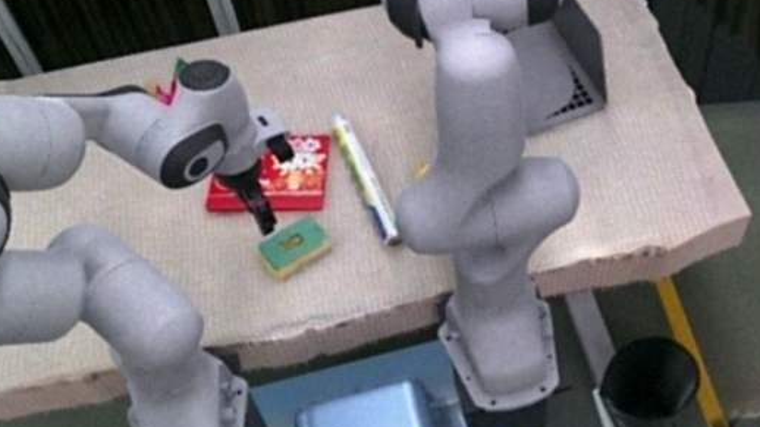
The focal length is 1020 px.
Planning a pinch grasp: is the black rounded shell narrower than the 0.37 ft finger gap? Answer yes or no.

No

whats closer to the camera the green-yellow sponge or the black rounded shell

The green-yellow sponge

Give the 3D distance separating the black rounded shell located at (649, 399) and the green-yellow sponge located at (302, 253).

3.3 ft

